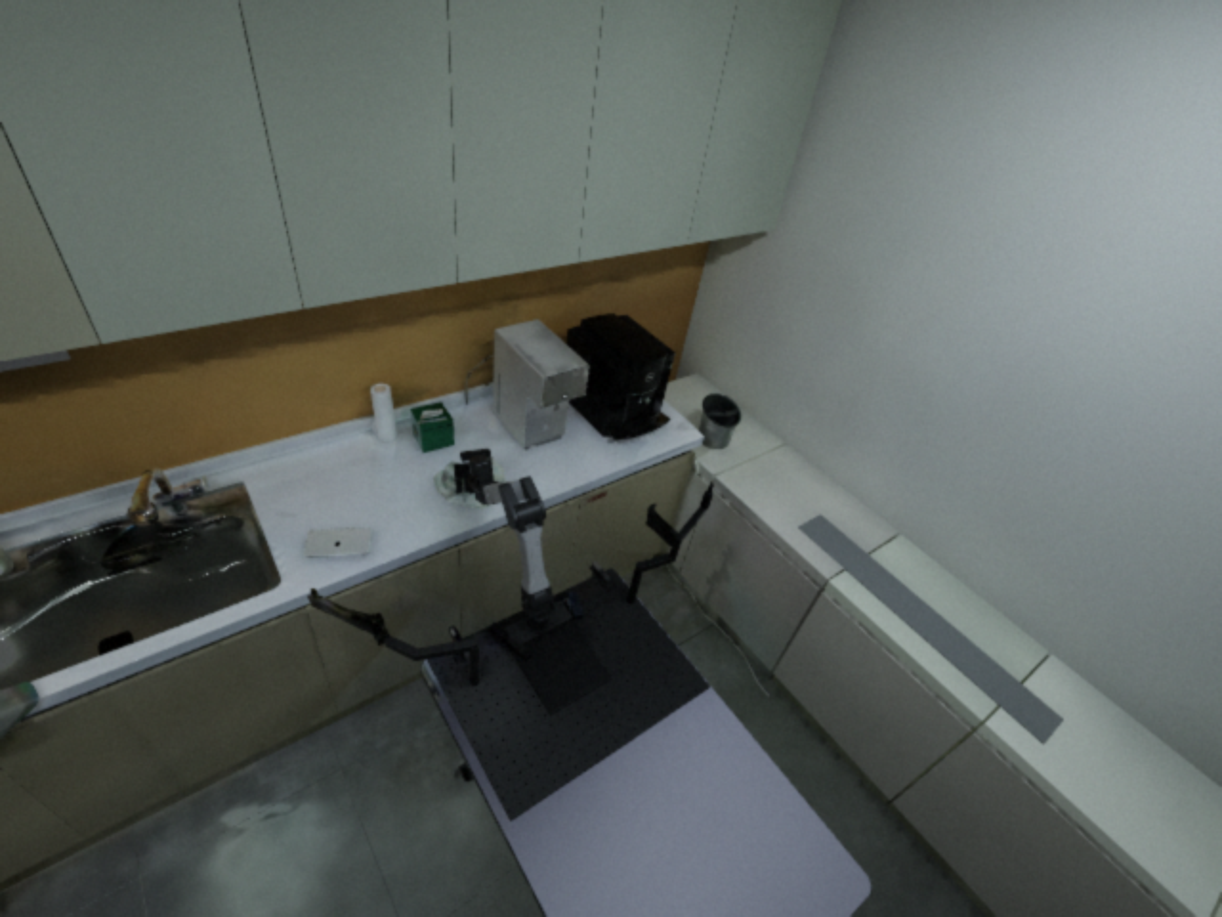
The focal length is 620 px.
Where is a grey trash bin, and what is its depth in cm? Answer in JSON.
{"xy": [720, 432], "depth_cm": 256.9}
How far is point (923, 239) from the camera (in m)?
2.003
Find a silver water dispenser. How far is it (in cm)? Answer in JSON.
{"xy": [531, 352], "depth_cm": 206.3}
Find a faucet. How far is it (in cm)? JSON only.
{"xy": [140, 499], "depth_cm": 155.9}
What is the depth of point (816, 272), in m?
2.357
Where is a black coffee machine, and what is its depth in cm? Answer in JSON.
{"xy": [631, 356], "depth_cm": 221.9}
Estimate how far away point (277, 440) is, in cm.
206.3
